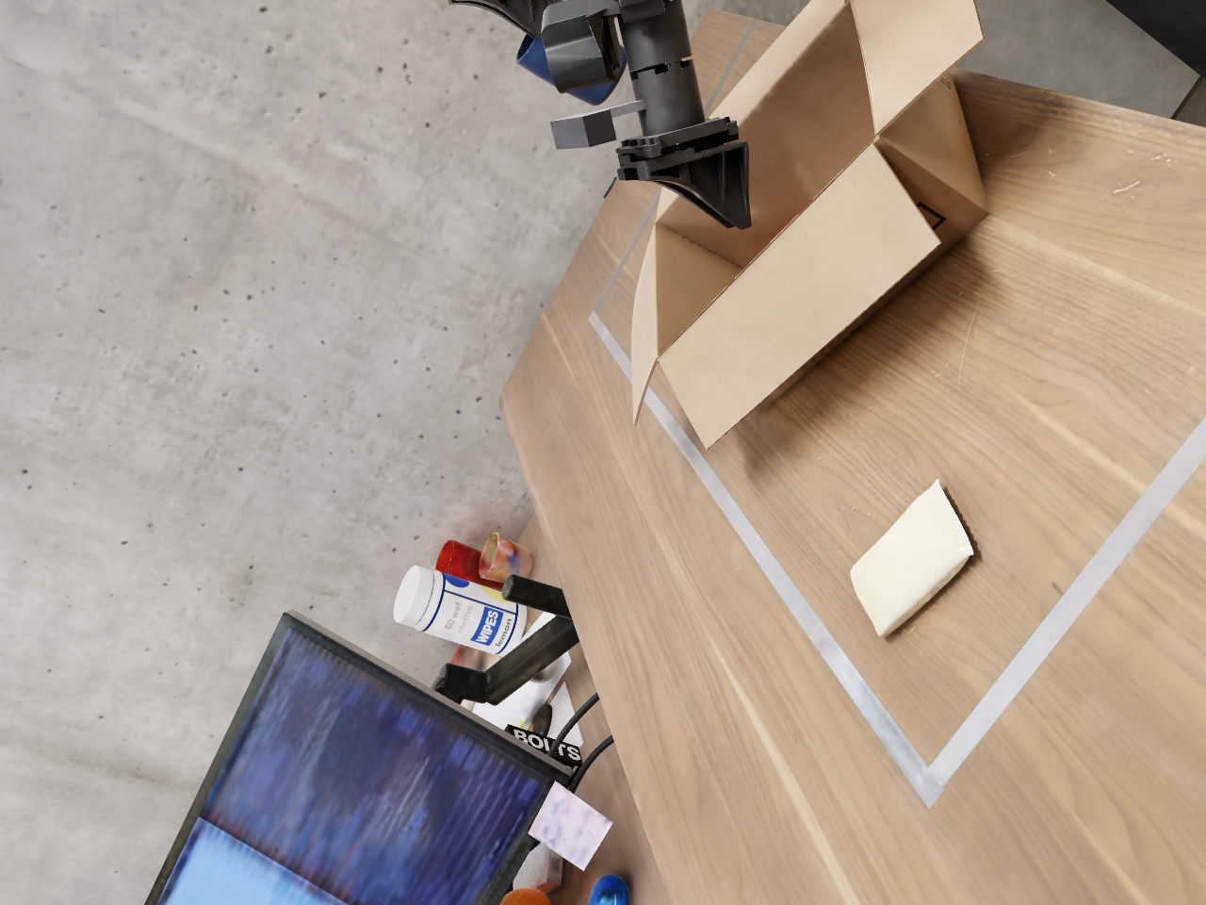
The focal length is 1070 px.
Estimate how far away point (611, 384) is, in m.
1.471
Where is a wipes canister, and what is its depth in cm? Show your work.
Position in the image: (470, 621)
Opposite edges: (398, 590), (523, 632)
Size in pixels = √((523 - 398)² + (632 - 590)²) = 132 px
Actual size ≈ 22.8 cm
Depth = focal length · actual size / size in pixels = 1070 · 22.8 / 132 = 184.8 cm
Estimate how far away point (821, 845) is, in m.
0.793
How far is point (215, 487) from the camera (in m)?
1.875
